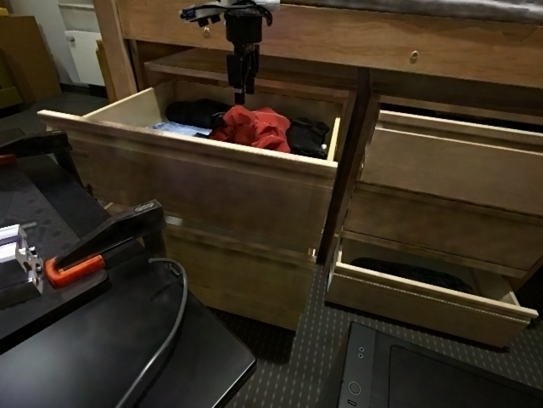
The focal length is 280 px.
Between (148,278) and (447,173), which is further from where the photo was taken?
(447,173)

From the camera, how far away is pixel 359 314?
1071 millimetres

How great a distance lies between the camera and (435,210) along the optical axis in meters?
0.890

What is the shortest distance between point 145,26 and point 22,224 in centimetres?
68.8

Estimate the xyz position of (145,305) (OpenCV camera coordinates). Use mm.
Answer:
(-106, 86, 236)

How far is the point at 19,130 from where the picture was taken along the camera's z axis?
0.491 metres

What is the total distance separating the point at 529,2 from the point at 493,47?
0.264 feet

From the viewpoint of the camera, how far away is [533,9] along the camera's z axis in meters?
0.531

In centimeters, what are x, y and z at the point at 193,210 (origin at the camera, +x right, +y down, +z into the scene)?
(-17.1, 1.4, 61.4)

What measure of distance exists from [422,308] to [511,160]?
543 millimetres

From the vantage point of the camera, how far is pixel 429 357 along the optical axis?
1.620ft

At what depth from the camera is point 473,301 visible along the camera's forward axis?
878 mm

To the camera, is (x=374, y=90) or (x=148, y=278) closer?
(x=148, y=278)

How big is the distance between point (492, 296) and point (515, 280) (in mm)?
102

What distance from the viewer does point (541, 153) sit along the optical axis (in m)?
0.661

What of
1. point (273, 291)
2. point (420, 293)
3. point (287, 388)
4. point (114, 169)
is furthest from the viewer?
point (420, 293)

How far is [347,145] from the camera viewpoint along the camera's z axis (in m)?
2.320

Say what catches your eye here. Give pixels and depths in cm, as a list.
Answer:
- drawer (377,212): 95.1 cm
